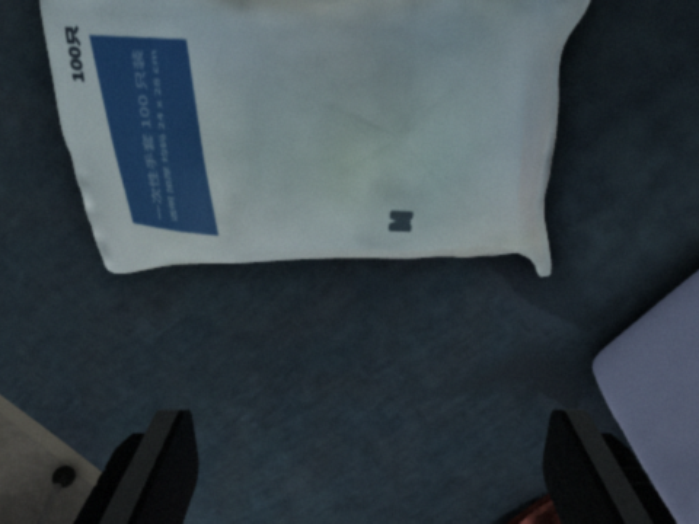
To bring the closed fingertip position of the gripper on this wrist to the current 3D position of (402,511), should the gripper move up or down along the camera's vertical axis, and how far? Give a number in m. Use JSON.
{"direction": "down", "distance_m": 0.086}

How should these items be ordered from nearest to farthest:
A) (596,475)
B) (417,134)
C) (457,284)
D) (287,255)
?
(596,475) → (417,134) → (287,255) → (457,284)

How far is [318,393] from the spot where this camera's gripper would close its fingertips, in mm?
116

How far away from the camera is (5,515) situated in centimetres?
128.6

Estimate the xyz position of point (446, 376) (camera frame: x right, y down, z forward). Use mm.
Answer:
(44, 51, 247)

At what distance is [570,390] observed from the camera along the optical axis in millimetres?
249

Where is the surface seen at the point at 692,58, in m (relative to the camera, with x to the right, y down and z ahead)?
(0.122, -0.072, 0.194)

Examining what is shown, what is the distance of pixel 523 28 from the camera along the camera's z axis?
0.564 ft

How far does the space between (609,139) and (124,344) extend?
0.711 feet

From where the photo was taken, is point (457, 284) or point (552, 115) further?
point (457, 284)

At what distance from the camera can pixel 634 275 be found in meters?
0.23

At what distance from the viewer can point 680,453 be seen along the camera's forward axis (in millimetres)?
181

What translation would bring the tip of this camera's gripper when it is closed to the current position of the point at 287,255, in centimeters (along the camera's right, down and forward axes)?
(-2.8, -4.3, 6.2)

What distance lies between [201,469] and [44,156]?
6.27 inches

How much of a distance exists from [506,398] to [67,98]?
0.21m

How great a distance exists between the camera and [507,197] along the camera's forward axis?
190 mm

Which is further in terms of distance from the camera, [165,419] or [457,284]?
[457,284]

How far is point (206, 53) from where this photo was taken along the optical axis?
16.9 cm

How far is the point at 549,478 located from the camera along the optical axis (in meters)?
0.13

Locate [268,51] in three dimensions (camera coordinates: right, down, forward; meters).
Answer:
(-0.024, -0.064, 0.167)

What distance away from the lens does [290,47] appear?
167 mm

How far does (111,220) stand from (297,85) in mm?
87

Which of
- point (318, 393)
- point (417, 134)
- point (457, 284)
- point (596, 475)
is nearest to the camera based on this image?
point (596, 475)

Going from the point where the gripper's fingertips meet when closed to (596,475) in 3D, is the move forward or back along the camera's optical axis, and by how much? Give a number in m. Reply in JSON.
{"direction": "back", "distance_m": 0.031}

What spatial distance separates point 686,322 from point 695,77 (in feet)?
0.30

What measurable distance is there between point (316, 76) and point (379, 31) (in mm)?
23

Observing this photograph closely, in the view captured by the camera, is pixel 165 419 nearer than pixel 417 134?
Yes
